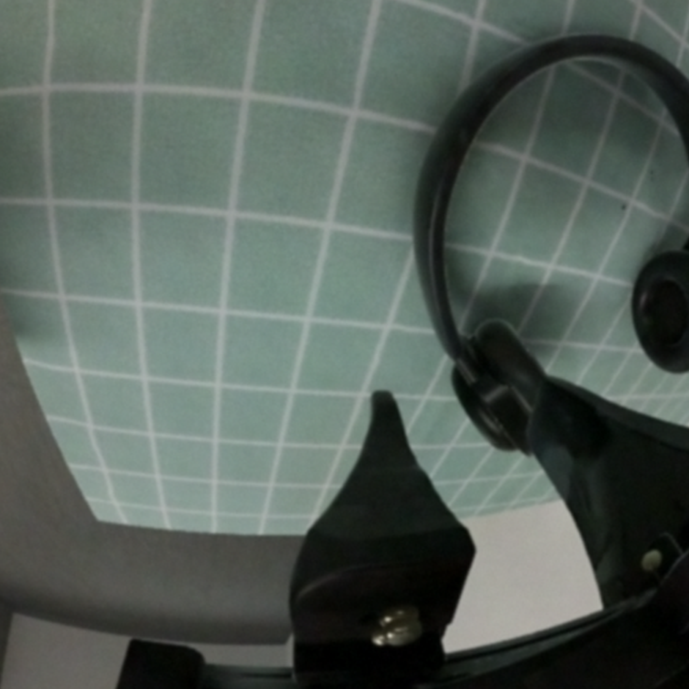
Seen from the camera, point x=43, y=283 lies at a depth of 0.158 meters.
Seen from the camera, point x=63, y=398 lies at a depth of 0.204 meters.
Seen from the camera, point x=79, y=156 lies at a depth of 0.128 meters.
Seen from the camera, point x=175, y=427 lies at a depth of 0.230 meters.
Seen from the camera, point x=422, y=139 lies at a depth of 0.149 meters.
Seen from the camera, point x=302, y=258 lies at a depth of 0.175 meters.
